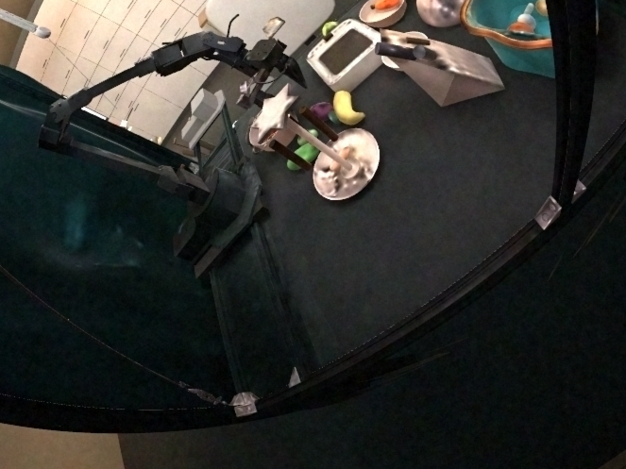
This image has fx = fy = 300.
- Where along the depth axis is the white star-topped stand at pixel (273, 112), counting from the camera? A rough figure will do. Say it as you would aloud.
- Thirty-seven centimetres
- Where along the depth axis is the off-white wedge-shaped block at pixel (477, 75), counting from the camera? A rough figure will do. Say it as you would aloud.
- Thirty-five centimetres
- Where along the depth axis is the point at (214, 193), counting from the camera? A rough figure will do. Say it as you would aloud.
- Fifty-eight centimetres
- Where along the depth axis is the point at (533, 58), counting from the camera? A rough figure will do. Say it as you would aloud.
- Twenty-nine centimetres
